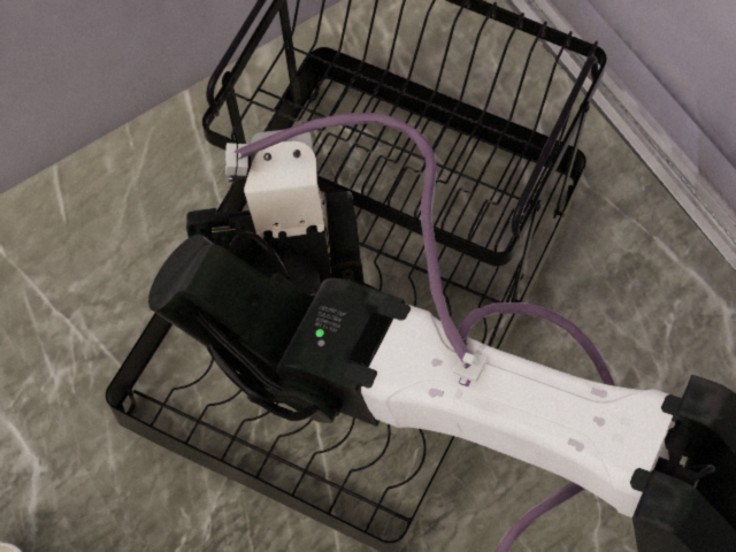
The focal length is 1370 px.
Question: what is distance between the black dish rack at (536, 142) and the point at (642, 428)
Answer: 56 centimeters

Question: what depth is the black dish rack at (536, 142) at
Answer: 128 centimeters

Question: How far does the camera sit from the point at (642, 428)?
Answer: 76 centimeters

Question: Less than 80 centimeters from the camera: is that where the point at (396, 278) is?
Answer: nope

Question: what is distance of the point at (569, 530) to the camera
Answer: 119 centimeters

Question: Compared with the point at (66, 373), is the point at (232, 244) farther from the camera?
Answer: nope

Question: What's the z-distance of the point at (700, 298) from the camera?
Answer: 127 centimeters

